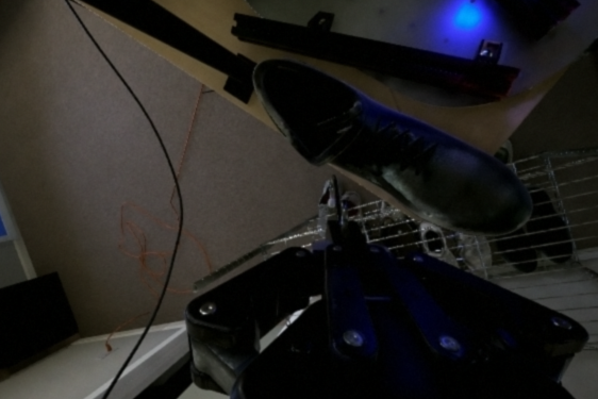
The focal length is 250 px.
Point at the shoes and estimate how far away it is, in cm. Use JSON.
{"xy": [289, 92], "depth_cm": 31.3}
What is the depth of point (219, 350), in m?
0.074
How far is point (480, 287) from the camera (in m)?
0.096
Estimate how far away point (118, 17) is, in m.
0.203
